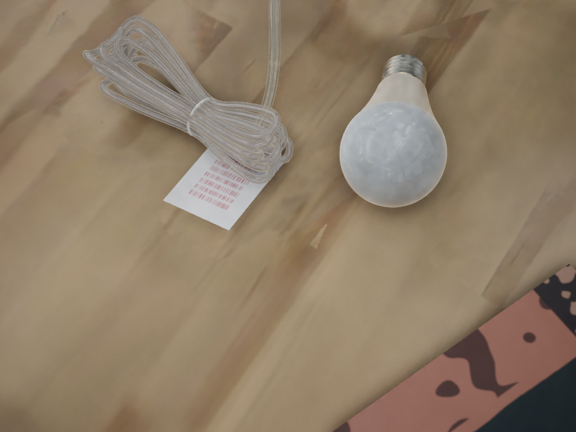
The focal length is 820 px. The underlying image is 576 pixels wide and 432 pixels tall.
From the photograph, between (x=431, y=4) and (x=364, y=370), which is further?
(x=431, y=4)

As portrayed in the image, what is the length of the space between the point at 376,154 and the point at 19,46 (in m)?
0.280

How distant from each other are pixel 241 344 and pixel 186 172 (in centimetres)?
11.5

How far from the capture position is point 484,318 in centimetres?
44.0

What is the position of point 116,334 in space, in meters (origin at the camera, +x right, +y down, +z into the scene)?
(-0.096, 0.067, 0.459)

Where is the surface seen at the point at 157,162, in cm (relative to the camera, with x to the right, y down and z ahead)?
(-8.1, -3.3, 50.8)

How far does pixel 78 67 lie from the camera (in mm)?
549

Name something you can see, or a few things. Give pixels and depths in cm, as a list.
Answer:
- bundled clear lamp cord (235, 156): 47.2 cm
- white lightbulb (403, 149): 42.8 cm

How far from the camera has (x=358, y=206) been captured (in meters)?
0.479

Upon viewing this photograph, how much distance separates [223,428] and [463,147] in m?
0.215

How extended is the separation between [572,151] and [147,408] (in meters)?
0.283

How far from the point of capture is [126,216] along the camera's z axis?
49.3cm

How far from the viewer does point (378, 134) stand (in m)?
0.431

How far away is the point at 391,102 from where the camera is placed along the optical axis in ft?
1.462

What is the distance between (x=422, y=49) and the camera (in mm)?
525

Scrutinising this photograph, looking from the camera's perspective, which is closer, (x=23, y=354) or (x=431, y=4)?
(x=23, y=354)

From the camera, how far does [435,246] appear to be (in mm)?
462

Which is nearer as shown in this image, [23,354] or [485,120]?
[23,354]
